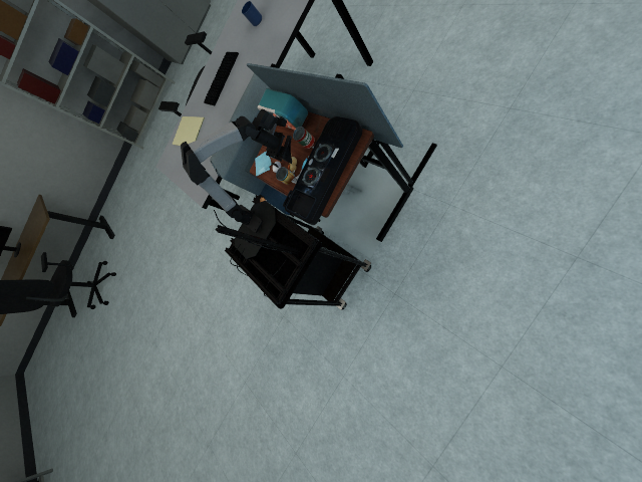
If I'm looking through this camera, how far away is the black toy stove at (334, 139) (m)?
1.2 meters
I need to know which is nearer the camera, the keyboard at (221, 79) or the spot at pixel (320, 92).
the spot at pixel (320, 92)
What is the true 3D distance from the keyboard at (221, 79) to the black toy stove at (334, 139) (m)?
1.1 meters
